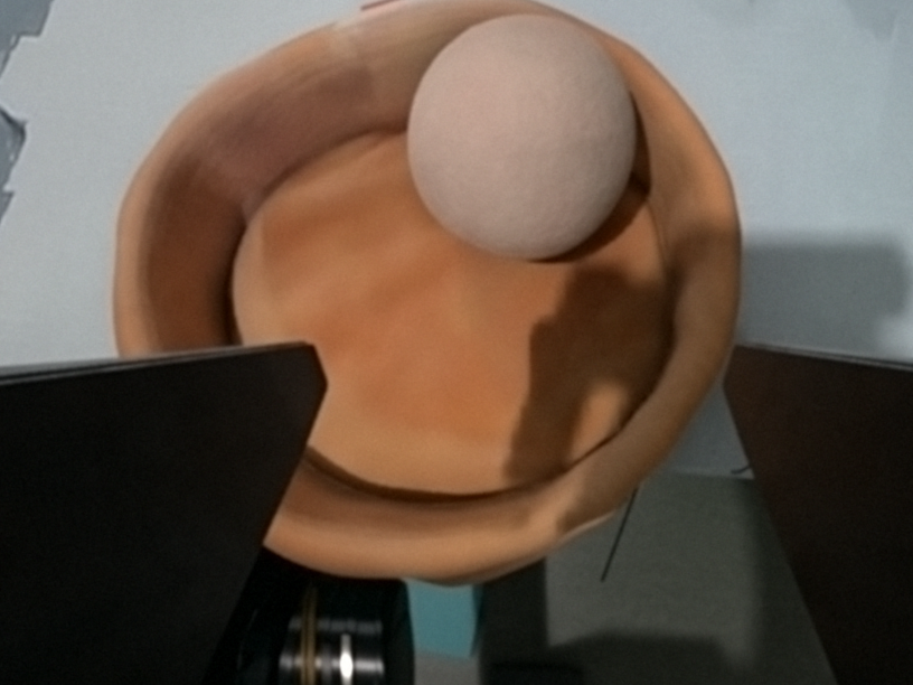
Operator: how much to nudge the hand left or right for the pale pinkish sphere
Robot: 0.4 in right
Operator: How much further along its pointing direction must the tool tip go to reach the level of pixel (572, 336)?
Robot: 3.8 in
Operator: Relative to my gripper, is pixel (603, 58) on the left or the right?
Robot: Right
Operator: gripper has to go left to reach pixel (646, 189)? Yes or no?
Robot: No
